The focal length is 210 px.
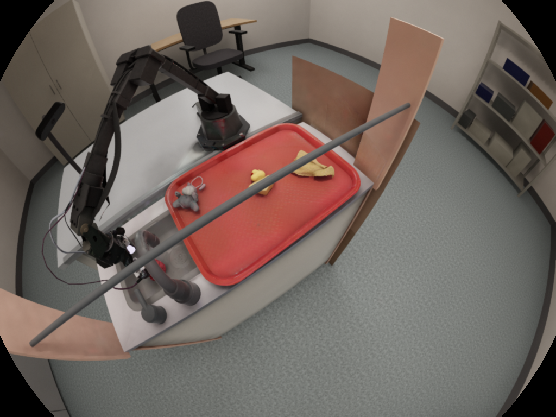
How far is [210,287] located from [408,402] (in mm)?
1287

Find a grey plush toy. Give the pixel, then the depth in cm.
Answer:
(188, 200), 42.5 cm

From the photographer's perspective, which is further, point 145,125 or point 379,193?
point 145,125

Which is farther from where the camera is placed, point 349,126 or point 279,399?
point 279,399

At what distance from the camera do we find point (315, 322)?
0.959 metres

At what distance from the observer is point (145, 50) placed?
8.12 inches

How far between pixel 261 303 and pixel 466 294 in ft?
4.428

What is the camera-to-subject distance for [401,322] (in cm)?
90.9

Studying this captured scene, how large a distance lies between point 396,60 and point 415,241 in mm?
1224

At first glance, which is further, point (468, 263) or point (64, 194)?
point (468, 263)

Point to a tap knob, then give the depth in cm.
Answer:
(146, 311), 29.8 cm

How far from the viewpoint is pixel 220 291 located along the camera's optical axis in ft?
1.192

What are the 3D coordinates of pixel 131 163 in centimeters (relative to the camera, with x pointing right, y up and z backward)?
(-46.0, 14.2, -53.8)

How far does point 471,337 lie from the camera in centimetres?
76.2

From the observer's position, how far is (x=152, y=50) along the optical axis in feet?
0.679

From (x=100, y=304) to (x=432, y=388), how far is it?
2169 mm

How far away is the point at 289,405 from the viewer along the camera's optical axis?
2.380ft

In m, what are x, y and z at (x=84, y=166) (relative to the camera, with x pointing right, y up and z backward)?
(-0.281, 0.060, -0.211)

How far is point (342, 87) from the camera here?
1.378ft
